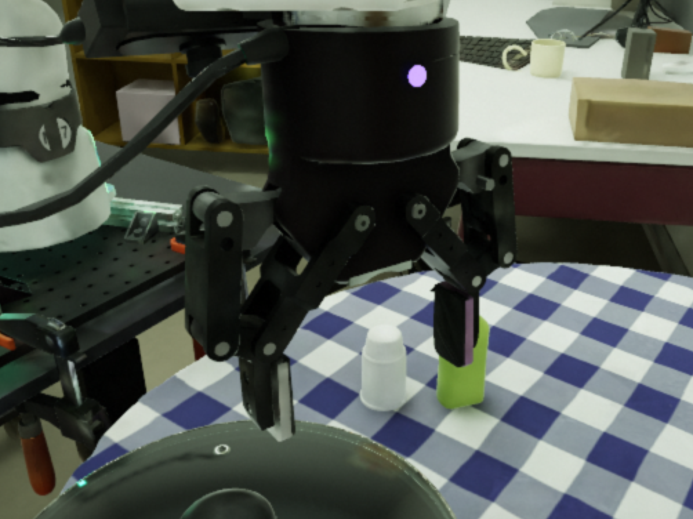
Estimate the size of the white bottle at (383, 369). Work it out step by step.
Actual span ~ 7.8 cm
Edge pixels: (383, 324), (383, 410)
Span in pixels = 410 - 324 = 86 px
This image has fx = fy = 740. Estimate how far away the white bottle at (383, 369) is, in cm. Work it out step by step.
Depth = focal length * actual span / span in pixels = 740 * 7.8 / 86 = 67.1 cm
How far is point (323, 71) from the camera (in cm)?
24.2
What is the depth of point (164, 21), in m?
0.29
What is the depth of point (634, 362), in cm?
74.6
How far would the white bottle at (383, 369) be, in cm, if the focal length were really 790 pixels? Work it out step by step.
Depth = focal length * actual span / span in pixels = 790 * 7.8 / 86 = 71.7 cm
